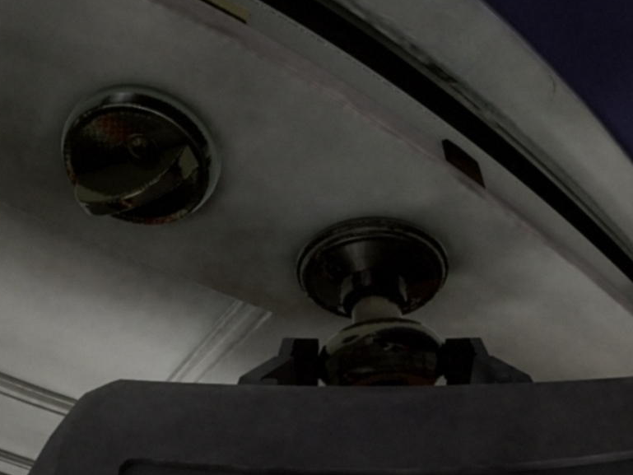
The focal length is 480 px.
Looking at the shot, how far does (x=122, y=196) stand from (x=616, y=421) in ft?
0.555

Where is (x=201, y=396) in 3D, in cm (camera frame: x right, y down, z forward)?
(-3.5, 4.7, 13.5)

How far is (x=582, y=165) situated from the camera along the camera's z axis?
0.264m

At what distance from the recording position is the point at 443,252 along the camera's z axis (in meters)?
0.200

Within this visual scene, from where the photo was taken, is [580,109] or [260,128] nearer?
[260,128]

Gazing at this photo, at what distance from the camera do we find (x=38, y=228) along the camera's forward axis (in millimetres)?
228

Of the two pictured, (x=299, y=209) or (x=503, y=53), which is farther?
(x=503, y=53)

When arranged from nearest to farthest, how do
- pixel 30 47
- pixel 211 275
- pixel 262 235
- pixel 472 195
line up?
pixel 30 47 → pixel 472 195 → pixel 262 235 → pixel 211 275

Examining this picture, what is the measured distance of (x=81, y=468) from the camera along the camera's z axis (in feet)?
0.331

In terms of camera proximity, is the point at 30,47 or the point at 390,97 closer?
the point at 30,47

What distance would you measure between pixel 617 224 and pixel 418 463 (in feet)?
0.914

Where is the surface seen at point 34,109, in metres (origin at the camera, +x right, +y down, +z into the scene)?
(-0.106, -0.051, 0.155)

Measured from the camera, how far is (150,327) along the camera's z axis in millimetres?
296

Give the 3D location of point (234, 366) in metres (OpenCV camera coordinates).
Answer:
(-0.054, 0.082, 0.295)

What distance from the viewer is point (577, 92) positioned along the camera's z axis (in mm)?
252

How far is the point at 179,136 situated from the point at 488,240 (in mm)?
134

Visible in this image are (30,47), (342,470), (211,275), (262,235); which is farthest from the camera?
(211,275)

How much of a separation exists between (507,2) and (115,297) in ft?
0.914

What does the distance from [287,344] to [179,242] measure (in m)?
0.069

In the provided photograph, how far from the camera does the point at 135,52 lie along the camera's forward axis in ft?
0.463

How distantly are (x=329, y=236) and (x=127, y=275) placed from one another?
0.129 m

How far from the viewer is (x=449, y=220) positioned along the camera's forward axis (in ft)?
0.631

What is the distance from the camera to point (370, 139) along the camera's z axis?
6.51 inches
